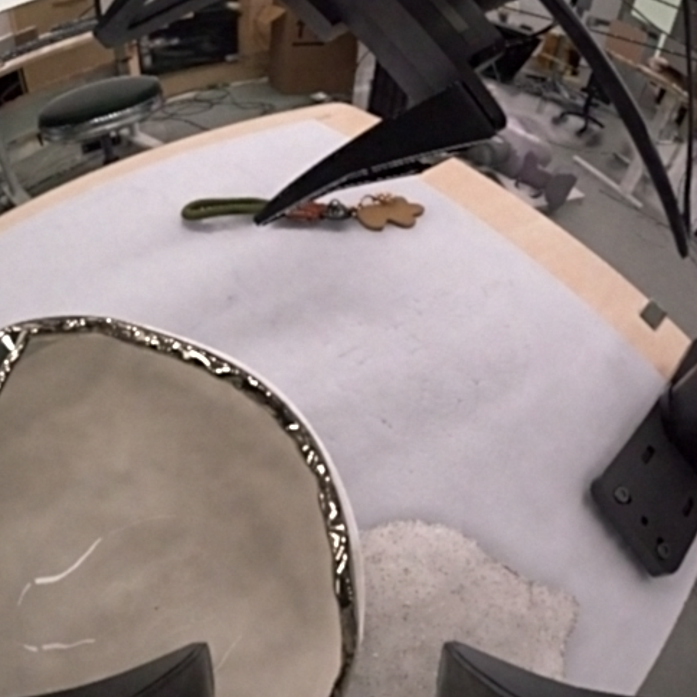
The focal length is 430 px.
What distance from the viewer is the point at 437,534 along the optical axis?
151 millimetres

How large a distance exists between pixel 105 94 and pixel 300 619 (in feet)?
3.505

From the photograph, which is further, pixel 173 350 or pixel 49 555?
pixel 49 555

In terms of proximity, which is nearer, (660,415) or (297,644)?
(297,644)

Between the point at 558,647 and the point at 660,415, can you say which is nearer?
the point at 558,647

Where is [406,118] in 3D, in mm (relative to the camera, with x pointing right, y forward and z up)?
(18, 117, 69)

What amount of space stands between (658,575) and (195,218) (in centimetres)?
34.9

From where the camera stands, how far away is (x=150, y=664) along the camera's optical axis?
0.155 feet

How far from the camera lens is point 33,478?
0.393 feet

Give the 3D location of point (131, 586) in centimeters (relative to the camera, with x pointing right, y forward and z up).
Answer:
(-7.8, 12.5, -8.6)

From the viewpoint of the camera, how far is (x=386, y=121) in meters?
0.119

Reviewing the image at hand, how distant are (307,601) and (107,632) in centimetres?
7.7

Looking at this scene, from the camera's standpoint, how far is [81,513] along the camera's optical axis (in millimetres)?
131

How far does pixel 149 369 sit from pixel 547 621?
16.7cm

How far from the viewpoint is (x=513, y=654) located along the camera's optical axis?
118 millimetres

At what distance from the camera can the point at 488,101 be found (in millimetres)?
112

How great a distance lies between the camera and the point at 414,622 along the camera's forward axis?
4.91 inches
